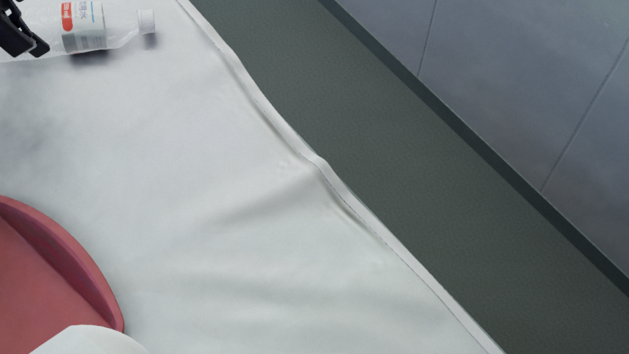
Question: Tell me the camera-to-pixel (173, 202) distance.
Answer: Roughly 101.2 cm.

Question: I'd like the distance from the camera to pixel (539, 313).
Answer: Around 174.9 cm.

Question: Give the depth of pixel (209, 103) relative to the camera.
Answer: I'd estimate 108.0 cm.

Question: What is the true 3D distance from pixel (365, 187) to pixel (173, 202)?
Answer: The distance is about 91.3 cm.

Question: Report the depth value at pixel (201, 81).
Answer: That's 109.2 cm.

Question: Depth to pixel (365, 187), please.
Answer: It's about 187.8 cm away.

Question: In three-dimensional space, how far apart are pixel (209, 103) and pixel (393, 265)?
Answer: I get 32.6 cm.

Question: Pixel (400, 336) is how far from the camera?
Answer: It's roughly 93.6 cm from the lens.

